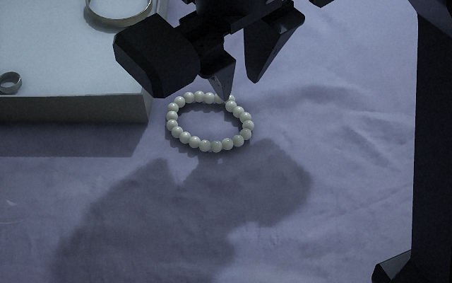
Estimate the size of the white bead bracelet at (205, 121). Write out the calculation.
Real span ≈ 7.7 cm
Endpoints: (166, 118), (254, 126)
Apparent span = √((254 − 166)² + (126 − 118)²) = 88 px
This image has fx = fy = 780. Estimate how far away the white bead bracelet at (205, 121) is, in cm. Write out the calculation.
Depth = focal length × real span / apparent span = 780 × 7.7 / 88 = 68.2 cm
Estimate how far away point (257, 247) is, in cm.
60.4
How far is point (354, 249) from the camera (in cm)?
59.9
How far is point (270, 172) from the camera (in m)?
0.65
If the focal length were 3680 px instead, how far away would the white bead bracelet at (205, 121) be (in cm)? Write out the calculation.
Depth = focal length × real span / apparent span = 3680 × 7.7 / 88 = 322.0 cm
